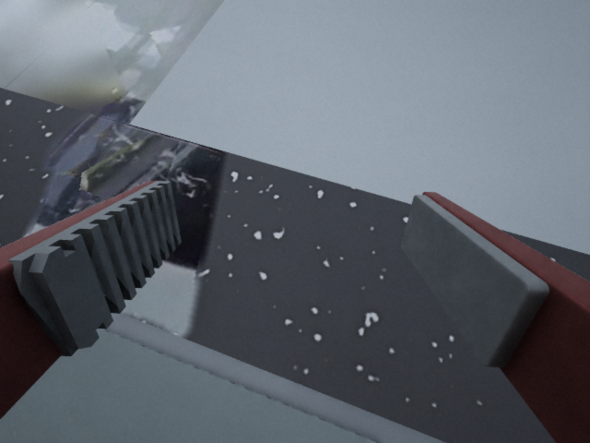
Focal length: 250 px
[request] Is the spot at (36, 427) nearer to the point the photo was taken from than the spot at (483, 348)? Return JSON.
[reply] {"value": false}
[request] Looking at this photo, what's the depth of the spot at (97, 419), in mm? Return JSON.
[reply] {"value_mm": 295}
[request] How far into the scene is the spot at (300, 413), counting from the camera, in mm? Return JSON.
[reply] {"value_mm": 297}
[request] For this image, determine the depth of the spot at (10, 414). Measure in mm. Return JSON.
[reply] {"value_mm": 297}
